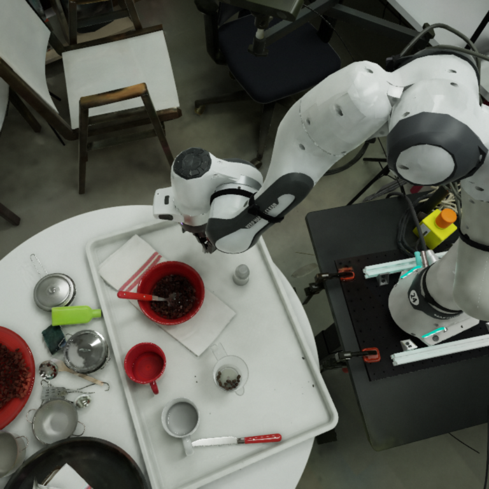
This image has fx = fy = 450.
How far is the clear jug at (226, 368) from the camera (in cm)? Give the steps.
Actual size ~ 8.0 cm
Edge pixels: (212, 370), (247, 367)
Size in the image = sqrt((247 - 212)**2 + (370 - 367)**2) = 35 px
Depth = focal length * actual size / size in the image = 450 * 8.0 / 35 = 102.9 cm
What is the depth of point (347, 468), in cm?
171.5
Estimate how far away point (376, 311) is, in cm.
113.3
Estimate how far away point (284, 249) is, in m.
2.052
